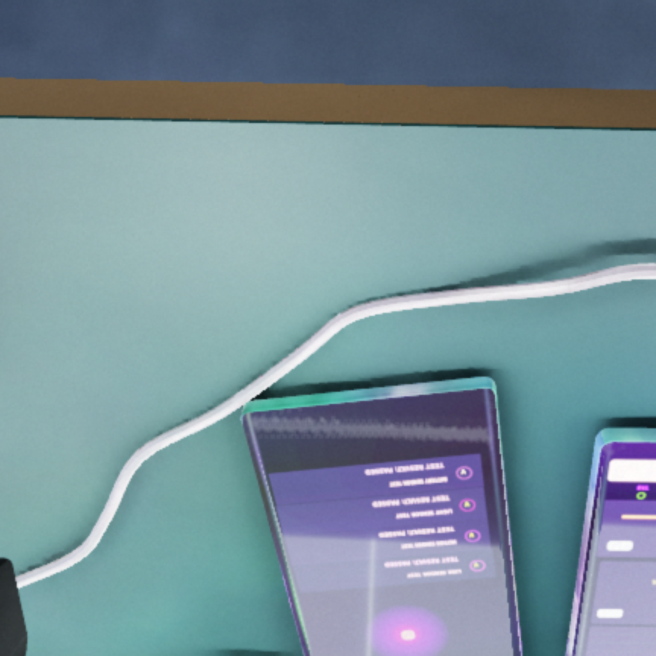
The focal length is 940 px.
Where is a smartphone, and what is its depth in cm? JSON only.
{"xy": [436, 577], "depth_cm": 29.8}
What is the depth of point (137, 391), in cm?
27.7
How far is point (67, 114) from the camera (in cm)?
23.8
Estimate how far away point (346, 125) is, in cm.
23.3
